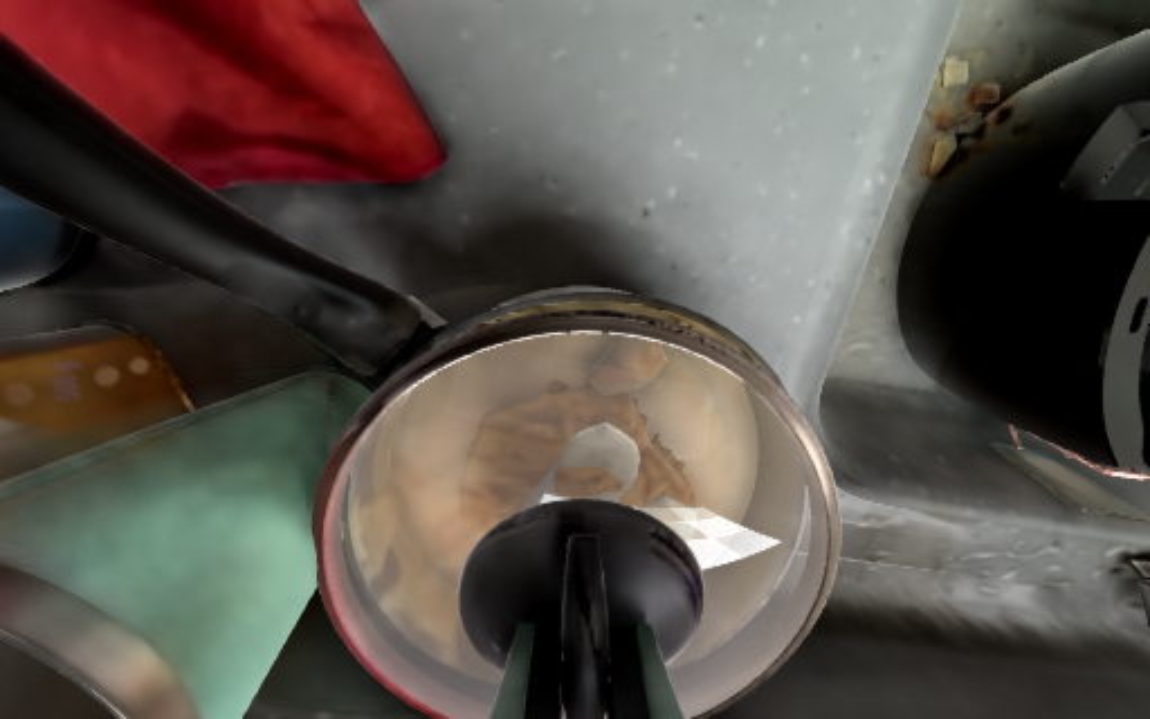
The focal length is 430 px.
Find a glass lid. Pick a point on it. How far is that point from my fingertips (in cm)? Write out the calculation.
Where the fingertips would meet: at (584, 668), depth ≈ 11.5 cm
Glass lid: at (679, 448), depth ≈ 12.0 cm
Ahead = object depth - fingertip depth = 12.0 - 11.5 = 0.5 cm
Right of the fingertips ≈ 2.7 cm
Down from the fingertips ≈ -5.8 cm
Distance = √(ahead² + right² + down²) = √(0.5² + 2.7² + (-5.8)²) = 6.4 cm
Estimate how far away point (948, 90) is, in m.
0.27
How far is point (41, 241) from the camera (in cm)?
17.0
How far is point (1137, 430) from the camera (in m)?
0.20
